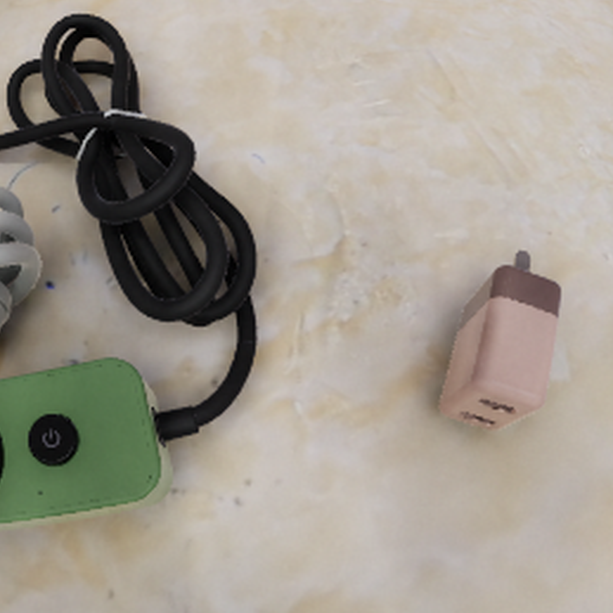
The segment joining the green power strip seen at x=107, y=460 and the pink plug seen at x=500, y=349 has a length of 12.3 cm.
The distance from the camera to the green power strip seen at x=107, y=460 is 15.6 cm.
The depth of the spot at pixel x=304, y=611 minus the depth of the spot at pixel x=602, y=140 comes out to -9.5 cm.
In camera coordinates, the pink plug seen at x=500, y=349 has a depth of 16.9 cm.
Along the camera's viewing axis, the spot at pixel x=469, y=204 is 24.0 cm out.
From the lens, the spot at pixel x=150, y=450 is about 15.9 cm away.
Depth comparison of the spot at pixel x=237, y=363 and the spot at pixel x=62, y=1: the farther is the spot at pixel x=62, y=1.
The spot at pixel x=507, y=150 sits 25.6 cm from the camera.
